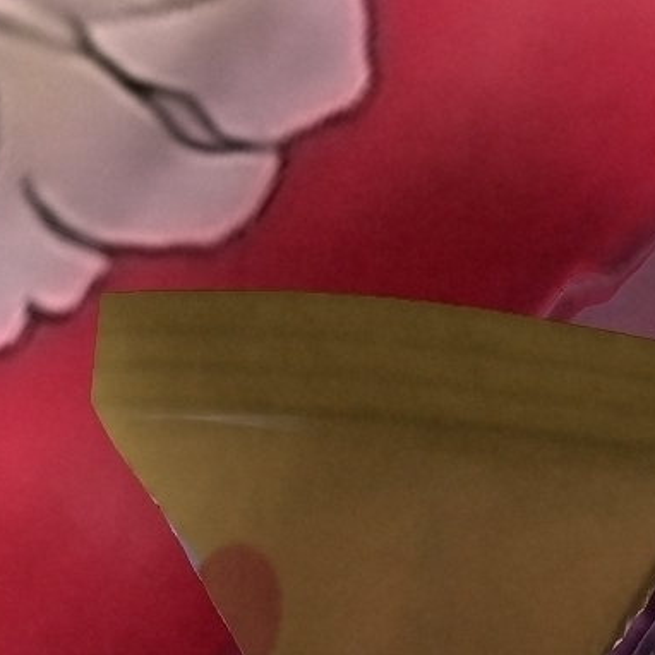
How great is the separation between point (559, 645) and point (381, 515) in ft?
0.044

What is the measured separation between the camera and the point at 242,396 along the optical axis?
0.236ft

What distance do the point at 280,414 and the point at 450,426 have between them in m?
0.011

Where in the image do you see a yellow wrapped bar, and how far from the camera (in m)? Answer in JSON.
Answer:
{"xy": [300, 472], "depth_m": 0.071}

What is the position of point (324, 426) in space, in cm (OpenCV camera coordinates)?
(0.0, 0.6, 7.2)

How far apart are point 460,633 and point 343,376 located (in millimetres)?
17

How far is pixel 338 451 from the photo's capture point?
7.2 centimetres

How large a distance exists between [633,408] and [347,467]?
0.061 ft

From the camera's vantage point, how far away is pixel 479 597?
68 millimetres

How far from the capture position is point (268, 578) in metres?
0.069

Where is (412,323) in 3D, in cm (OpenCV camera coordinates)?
(0.5, 0.0, 6.9)

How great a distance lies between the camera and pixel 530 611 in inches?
2.67

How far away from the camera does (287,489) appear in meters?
0.071

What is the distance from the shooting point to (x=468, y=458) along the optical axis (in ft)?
0.235

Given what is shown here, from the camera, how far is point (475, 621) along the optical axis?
0.068 metres
